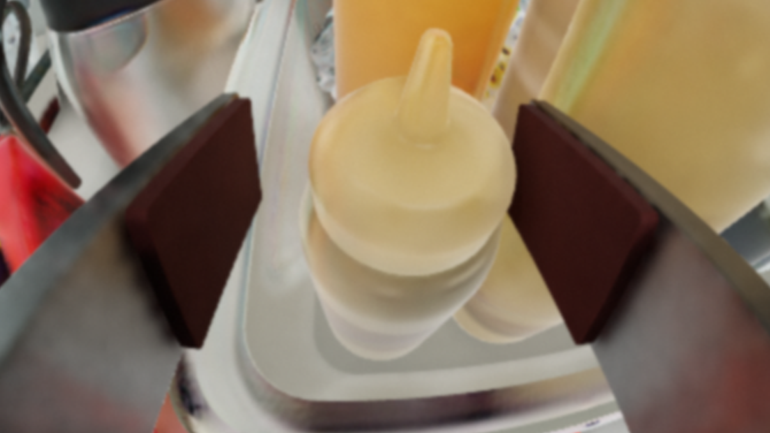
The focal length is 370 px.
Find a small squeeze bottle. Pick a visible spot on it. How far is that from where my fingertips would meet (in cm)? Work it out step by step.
Where the fingertips would meet: pixel (385, 151), depth ≈ 7.5 cm
Small squeeze bottle: pixel (360, 294), depth ≈ 7.7 cm
Ahead = object depth − fingertip depth = 7.7 − 7.5 = 0.2 cm
Right of the fingertips ≈ -0.5 cm
Down from the fingertips ≈ 3.0 cm
Total distance = √(ahead² + right² + down²) = √(0.2² + (-0.5)² + 3.0²) = 3.0 cm
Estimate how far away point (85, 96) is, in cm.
13.8
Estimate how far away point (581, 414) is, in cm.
7.8
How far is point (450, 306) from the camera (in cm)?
8.1
